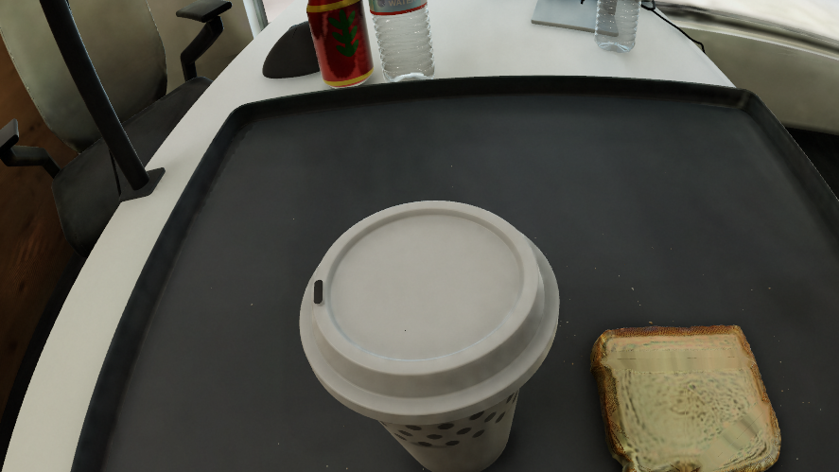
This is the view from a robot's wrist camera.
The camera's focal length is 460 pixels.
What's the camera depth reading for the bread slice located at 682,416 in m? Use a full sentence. The camera sees the bread slice located at 682,416 at a depth of 0.234 m.
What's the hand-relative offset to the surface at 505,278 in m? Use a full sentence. Measured from the fingertips in the gripper frame, the surface at 505,278 lies 0.006 m right, 0.019 m up and 0.065 m forward.
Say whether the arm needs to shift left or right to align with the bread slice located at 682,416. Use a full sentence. Relative to the gripper, the bread slice located at 682,416 is on the right.
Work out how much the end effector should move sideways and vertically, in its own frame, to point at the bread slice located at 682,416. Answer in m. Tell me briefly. Go 0.110 m right and 0.082 m down.
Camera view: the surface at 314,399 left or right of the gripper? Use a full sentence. With the gripper as reference, the surface at 314,399 sits to the left.
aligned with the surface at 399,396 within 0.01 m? No
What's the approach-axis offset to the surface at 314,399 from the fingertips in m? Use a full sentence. Along the gripper's pointing direction, the surface at 314,399 lies ahead of the fingertips by 0.137 m.
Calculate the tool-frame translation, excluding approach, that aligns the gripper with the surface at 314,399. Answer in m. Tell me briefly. You'd move 0.103 m left and 0.086 m down.
